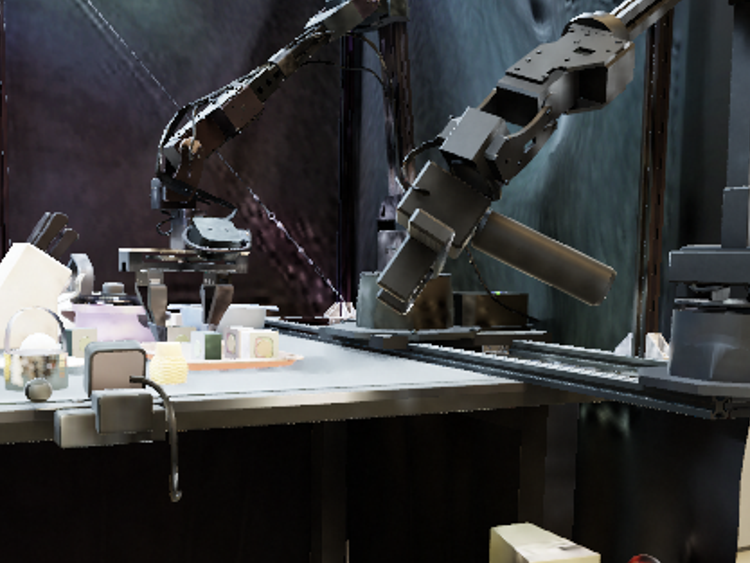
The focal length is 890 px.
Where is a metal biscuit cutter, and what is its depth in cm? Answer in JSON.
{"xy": [18, 375], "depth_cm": 78.5}
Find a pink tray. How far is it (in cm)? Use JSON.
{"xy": [285, 360], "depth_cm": 99.7}
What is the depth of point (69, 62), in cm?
141.5
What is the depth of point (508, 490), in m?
1.359
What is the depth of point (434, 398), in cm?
87.6
